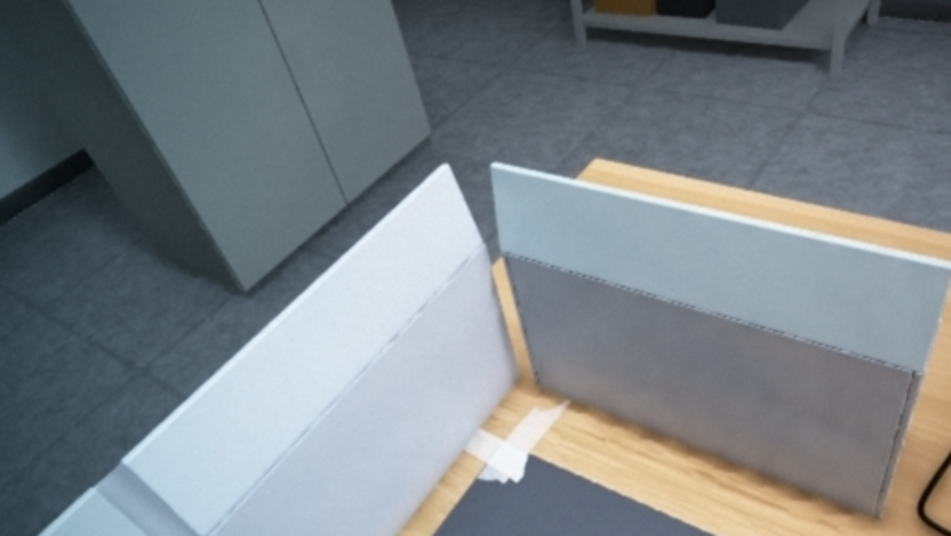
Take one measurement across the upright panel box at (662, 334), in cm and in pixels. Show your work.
Physical size ≈ 35.4 cm
Edges: (513, 301), (920, 392)
Apparent size = √((920 - 513)² + (392 - 301)²) = 417 px
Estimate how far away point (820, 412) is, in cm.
58.3
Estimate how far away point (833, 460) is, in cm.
61.4
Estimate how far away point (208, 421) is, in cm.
50.5
